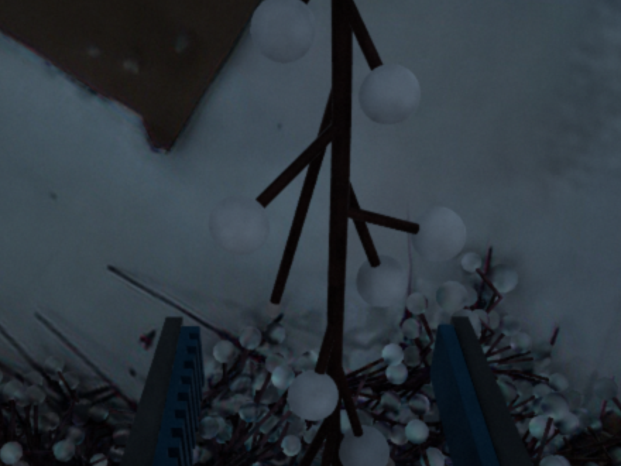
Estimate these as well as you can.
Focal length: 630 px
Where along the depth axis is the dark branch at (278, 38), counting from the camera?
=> 93 mm.
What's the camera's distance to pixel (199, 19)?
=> Depth: 290 mm.
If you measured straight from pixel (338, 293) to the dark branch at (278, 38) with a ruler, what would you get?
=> roughly 52 mm
